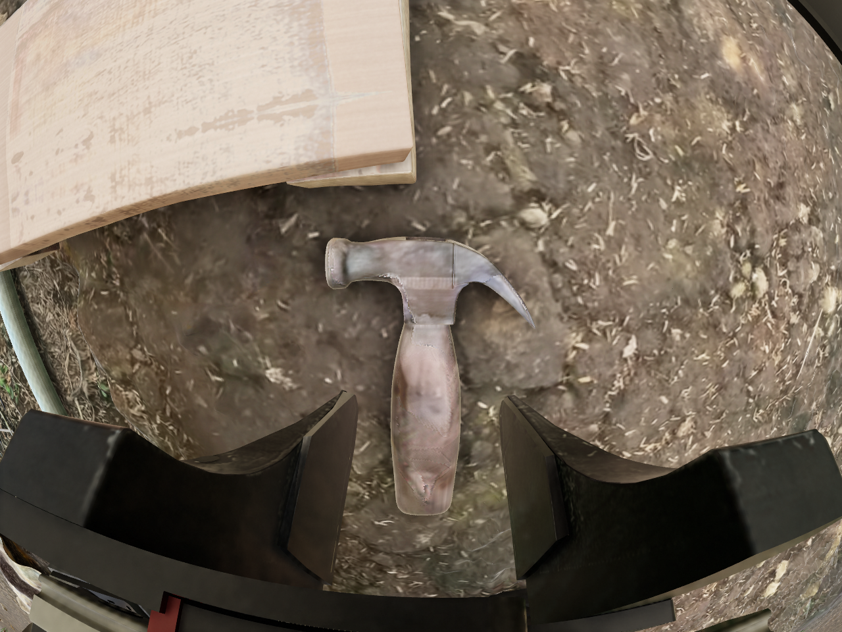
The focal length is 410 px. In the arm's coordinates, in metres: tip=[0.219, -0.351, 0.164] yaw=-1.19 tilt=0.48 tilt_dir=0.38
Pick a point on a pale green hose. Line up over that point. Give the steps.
Pale green hose: at (36, 379)
Where the gripper would land: (428, 328)
Offset right in the picture: about -0.365 m
Offset up in the picture: about -0.068 m
Picture right, in the arm's axes = (cos(yaw), sin(yaw)) = (cos(-1.19), sin(-1.19)) = (0.372, -0.928)
Picture up, in the arm's axes = (-sin(yaw), cos(yaw)) = (0.928, 0.372)
Move = offset right * picture right + offset up * picture up = -0.365 * (0.372, -0.928) + (-0.068) * (0.928, 0.372) = (-0.199, 0.313) m
Target = tip + move = (0.219, -0.351) + (-0.199, 0.313) = (0.020, -0.038) m
Distance to move = sqrt((-0.199)^2 + 0.313^2) = 0.371 m
Lined up before moving (within 0.02 m)? 0.371 >= 0.02, so no
